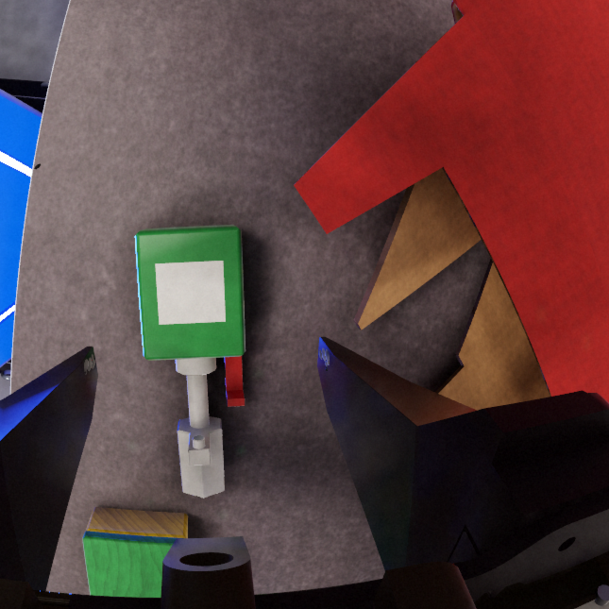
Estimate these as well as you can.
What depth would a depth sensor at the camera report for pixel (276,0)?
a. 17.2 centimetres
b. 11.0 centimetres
a

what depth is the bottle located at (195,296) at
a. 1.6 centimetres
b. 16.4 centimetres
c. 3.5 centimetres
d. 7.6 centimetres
b

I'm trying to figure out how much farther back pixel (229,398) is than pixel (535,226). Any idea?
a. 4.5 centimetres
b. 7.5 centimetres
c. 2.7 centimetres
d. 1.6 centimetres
a

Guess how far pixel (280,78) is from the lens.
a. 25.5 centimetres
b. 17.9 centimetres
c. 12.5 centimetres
b

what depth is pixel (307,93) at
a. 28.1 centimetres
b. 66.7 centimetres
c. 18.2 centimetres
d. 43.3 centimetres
c

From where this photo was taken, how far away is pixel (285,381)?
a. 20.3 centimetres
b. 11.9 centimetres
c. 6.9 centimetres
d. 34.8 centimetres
a

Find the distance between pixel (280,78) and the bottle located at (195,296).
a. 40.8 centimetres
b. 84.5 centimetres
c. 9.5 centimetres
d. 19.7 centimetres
c

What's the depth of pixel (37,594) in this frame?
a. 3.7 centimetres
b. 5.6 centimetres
b

